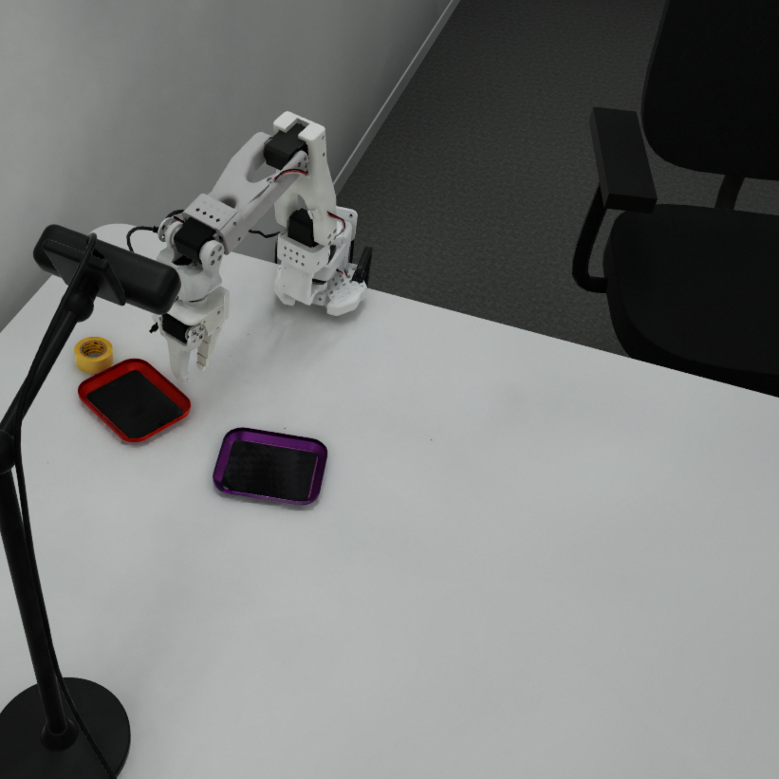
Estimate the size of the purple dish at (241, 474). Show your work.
Physical span ≈ 10.8 cm
Edge pixels: (217, 457), (323, 474)
Apparent span = √((323 − 217)² + (474 − 457)²) = 107 px
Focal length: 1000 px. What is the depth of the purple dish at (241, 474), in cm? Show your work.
Depth = focal length × physical span ÷ apparent span = 1000 × 10.8 ÷ 107 = 100.9 cm
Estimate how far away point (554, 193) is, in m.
2.74
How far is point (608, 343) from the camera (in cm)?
231.4
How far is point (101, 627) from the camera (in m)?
0.88
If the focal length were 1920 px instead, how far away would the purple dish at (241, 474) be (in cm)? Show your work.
Depth = focal length × physical span ÷ apparent span = 1920 × 10.8 ÷ 107 = 193.8 cm
